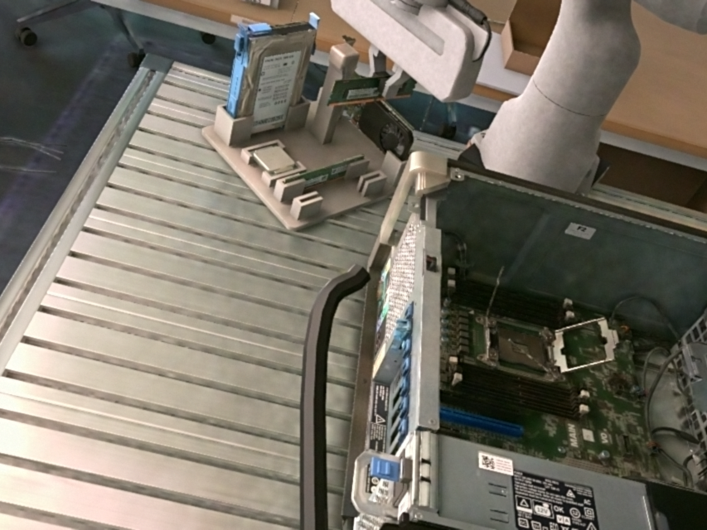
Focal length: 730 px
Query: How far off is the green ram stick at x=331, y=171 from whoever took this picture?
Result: Depth: 94.4 centimeters.
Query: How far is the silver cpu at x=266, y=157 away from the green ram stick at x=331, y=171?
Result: 8.5 centimeters or so.
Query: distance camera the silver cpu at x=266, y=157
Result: Approximately 93.4 centimeters.
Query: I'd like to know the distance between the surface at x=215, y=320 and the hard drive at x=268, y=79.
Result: I get 33.6 centimeters.
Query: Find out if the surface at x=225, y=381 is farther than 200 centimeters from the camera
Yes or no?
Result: no
